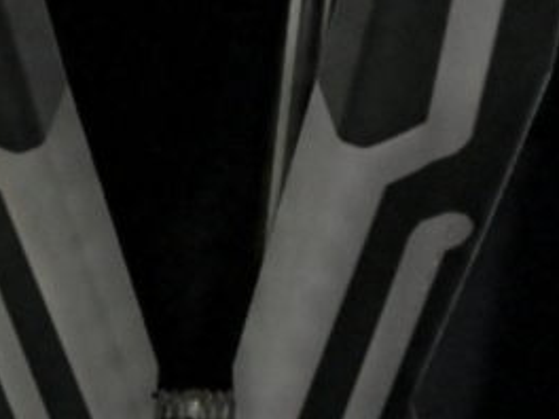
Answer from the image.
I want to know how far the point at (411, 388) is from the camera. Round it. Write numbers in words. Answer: Nine centimetres.
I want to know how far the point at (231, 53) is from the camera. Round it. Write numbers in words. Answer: Eleven centimetres.
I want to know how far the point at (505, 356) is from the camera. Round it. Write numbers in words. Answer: Twelve centimetres.
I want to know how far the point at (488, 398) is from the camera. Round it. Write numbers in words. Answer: Thirteen centimetres.
